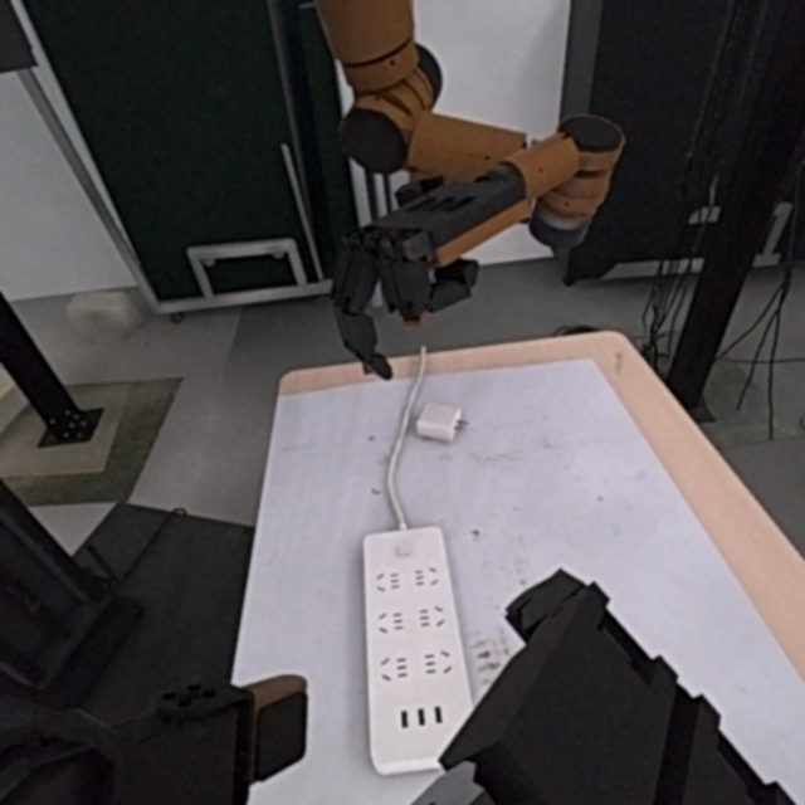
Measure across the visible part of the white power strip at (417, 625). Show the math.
Actual span: about 21.4 cm
Opposite edges: (414, 528), (422, 769)
Span in pixels = sqrt((422 - 414)^2 + (769 - 528)^2) = 241 px
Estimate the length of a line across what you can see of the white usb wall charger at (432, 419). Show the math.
Actual span: about 5.4 cm
Opposite edges: (419, 417), (457, 425)
Span in pixels = sqrt((457 - 419)^2 + (425 - 417)^2) = 39 px
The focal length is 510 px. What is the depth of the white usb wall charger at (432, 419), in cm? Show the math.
Depth = focal length * actual span / span in pixels = 510 * 5.4 / 39 = 70.6 cm
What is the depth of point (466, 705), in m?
0.418
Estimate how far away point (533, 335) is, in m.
2.042
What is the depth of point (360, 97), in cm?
65.5
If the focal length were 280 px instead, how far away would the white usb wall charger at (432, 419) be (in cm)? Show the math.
Depth = focal length * actual span / span in pixels = 280 * 5.4 / 39 = 38.8 cm
